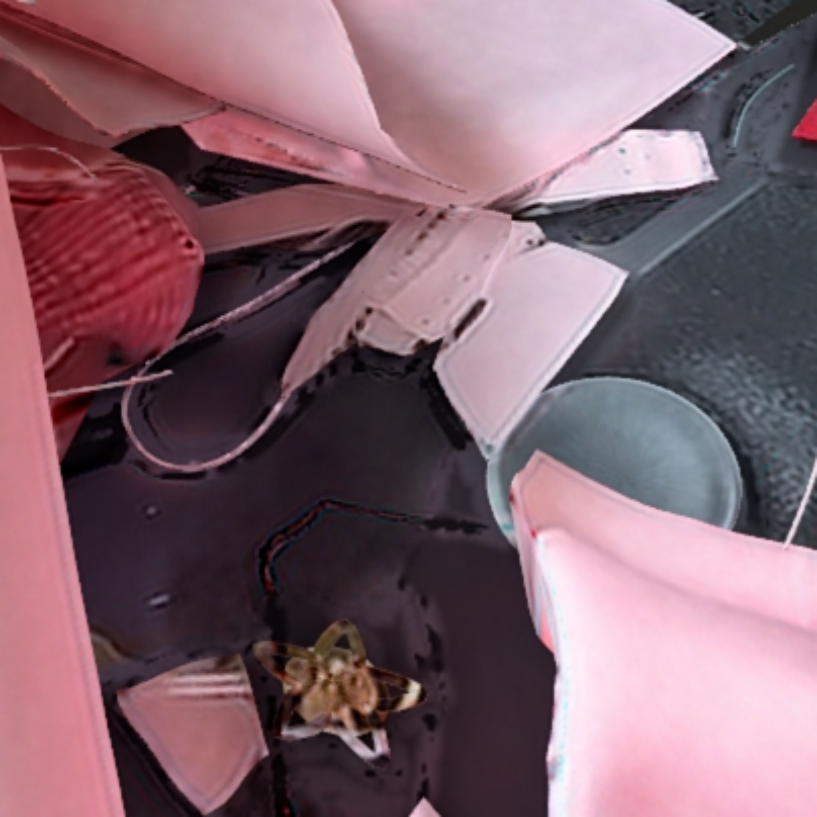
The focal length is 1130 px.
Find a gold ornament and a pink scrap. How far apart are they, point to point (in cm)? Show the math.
Gold ornament: at (346, 694), depth ≈ 14.9 cm
Pink scrap: at (211, 735), depth ≈ 15.1 cm
Gap across the image ≈ 1.9 cm
Depth gap = 15.1 - 14.9 = 0.2 cm
Straight-line distance = √(gap across the image² + depth gap²) = √(1.9² + 0.2²) = 1.9 cm
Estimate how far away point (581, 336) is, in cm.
17.3
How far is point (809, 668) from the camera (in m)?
0.121
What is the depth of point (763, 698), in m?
0.118
